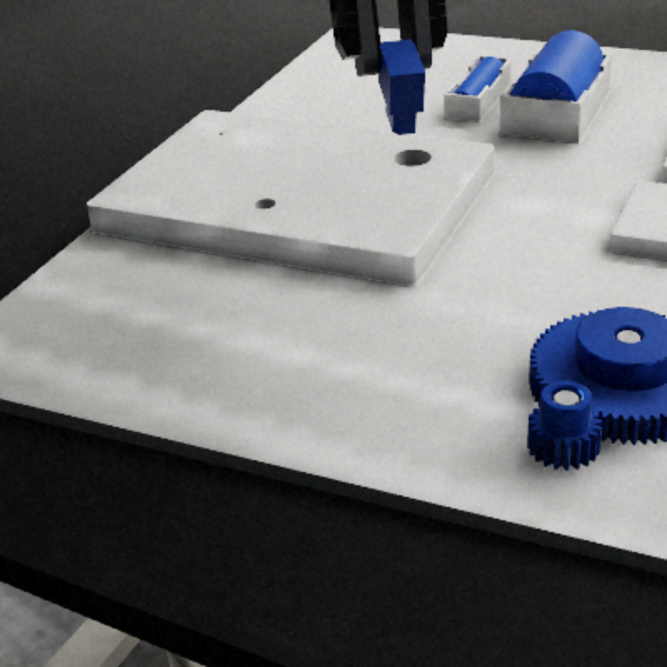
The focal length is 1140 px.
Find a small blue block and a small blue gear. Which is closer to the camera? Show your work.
Small blue block: pixel (399, 85), depth ≈ 38.2 cm
Small blue gear: pixel (582, 434), depth ≈ 34.4 cm
Compare the depths: 34.4 < 38.2
Answer: small blue gear
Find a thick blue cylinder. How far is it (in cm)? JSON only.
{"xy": [566, 64], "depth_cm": 53.6}
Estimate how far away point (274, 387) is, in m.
0.390
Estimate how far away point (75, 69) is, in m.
0.676
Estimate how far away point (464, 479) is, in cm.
34.6
